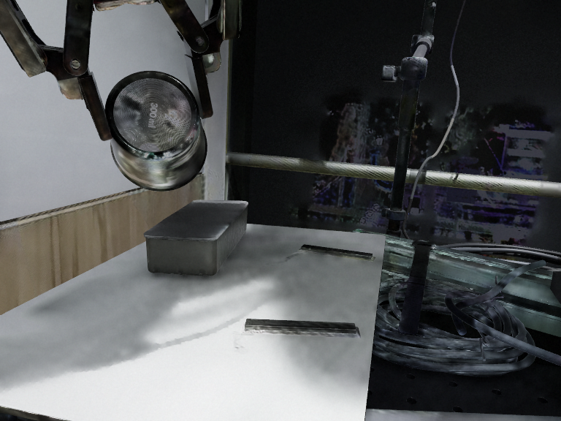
Query: Which one is deeper in the image, the spot at pixel x=28, y=134 or the dark grey cable coil @ x=492, y=349?
Result: the spot at pixel x=28, y=134
Query: Which one is deeper in the image, the metal cup @ x=165, y=118 or the spot at pixel x=456, y=105?
Result: the spot at pixel x=456, y=105
Query: Which one is deeper in the image, the spot at pixel x=209, y=392 or the grey rectangular block @ x=191, y=243?
Result: the grey rectangular block @ x=191, y=243
